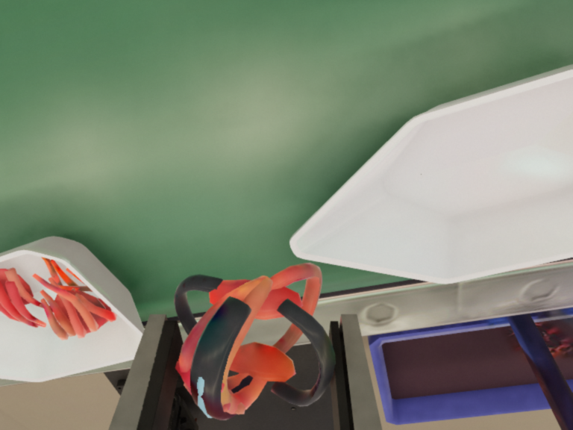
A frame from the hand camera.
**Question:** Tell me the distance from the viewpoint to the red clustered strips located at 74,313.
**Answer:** 0.212 metres

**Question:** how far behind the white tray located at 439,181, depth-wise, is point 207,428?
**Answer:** 0.950 metres

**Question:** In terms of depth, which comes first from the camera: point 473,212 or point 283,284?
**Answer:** point 283,284

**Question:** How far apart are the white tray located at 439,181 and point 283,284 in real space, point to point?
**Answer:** 0.103 metres

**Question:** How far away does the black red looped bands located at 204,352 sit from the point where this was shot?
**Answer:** 0.092 metres

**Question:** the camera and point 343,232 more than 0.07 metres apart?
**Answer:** yes

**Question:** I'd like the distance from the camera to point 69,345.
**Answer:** 0.238 metres

